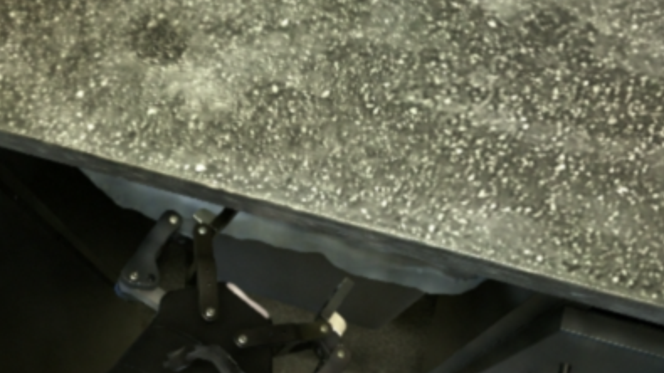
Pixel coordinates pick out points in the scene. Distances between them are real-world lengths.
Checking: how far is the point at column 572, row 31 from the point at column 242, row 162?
196mm.
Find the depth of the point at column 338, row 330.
562mm.
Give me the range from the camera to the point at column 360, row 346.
1288mm.
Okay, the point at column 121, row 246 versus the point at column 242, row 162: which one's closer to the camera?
The point at column 242, row 162.
